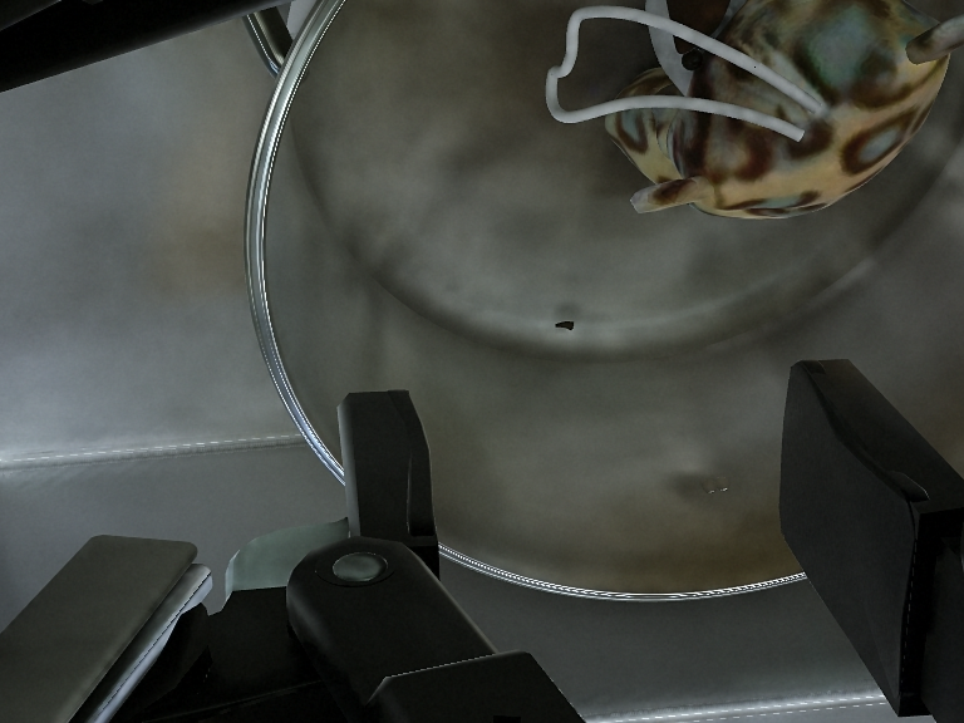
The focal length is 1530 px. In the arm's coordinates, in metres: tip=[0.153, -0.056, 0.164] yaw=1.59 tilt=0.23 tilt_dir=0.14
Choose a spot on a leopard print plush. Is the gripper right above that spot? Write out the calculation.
Leopard print plush: at (798, 102)
Going straight down, the gripper lands at: (473, 83)
Gap right in the image ≈ 0.033 m
Gap up in the image ≈ 0.021 m
Image right, in the arm's axes = (cos(yaw), sin(yaw)) = (cos(1.59), sin(1.59)) = (-0.019, 1.000)
Image up, in the arm's axes = (-sin(yaw), cos(yaw)) = (-1.000, -0.019)
Move = gap right · image right + gap up · image up = 0.033 · (-0.019, 1.000) + 0.021 · (-1.000, -0.019) = (-0.022, 0.033) m
Goal = tip + move = (0.153, -0.056) + (-0.022, 0.033) = (0.131, -0.023) m
Distance to move = √((-0.022)² + 0.033²) = 0.040 m
Lined up (within 0.02 m)? 0.040 ≥ 0.02, so no
